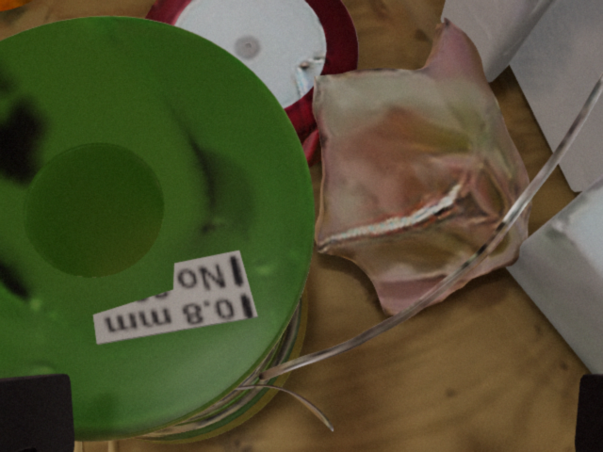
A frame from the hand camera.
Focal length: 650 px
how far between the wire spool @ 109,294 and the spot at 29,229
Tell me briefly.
About 25 mm, straight-line.
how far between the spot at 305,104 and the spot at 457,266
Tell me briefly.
About 79 mm, straight-line.
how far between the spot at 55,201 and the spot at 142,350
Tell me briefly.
About 49 mm, straight-line.
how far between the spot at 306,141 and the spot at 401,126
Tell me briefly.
About 40 mm, straight-line.
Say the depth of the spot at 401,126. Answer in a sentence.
The camera is 211 mm from the spot at 401,126.
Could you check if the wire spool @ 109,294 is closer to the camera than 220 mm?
Yes
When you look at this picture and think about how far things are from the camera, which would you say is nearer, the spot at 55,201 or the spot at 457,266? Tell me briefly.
The spot at 55,201, by the look of it.
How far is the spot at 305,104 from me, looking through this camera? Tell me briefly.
Roughly 233 mm.
